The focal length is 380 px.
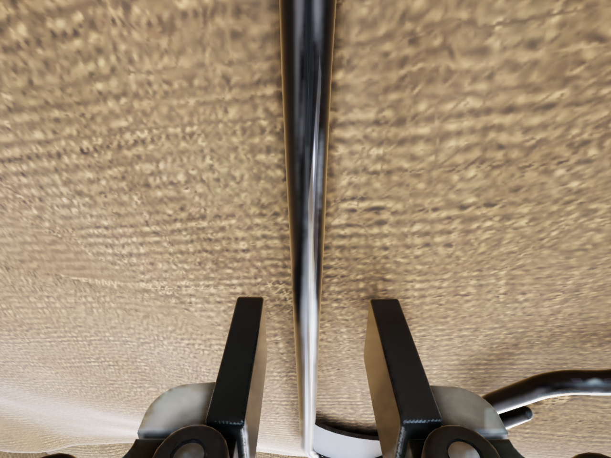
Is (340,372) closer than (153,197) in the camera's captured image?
No

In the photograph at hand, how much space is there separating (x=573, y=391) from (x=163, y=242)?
0.120 m

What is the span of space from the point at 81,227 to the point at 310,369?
0.074 m

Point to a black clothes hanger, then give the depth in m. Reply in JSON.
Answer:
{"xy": [315, 56], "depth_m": 0.047}

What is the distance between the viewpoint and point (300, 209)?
6.6 centimetres

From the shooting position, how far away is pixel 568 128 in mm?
65

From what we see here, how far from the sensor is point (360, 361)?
0.132 meters

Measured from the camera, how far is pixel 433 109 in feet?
0.214

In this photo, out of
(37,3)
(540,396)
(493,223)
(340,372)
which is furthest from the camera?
(340,372)

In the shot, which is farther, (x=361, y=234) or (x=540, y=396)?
(x=540, y=396)

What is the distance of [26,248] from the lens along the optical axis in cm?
10.7

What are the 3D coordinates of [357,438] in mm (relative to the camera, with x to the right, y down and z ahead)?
(23, 93, 170)

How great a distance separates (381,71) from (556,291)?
0.074m

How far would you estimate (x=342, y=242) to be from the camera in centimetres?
9.2

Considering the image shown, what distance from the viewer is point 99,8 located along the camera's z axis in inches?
2.37

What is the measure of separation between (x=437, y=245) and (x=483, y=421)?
3.7 cm

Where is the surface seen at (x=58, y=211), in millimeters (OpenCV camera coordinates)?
(-60, -4, 94)

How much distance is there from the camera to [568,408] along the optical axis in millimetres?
146
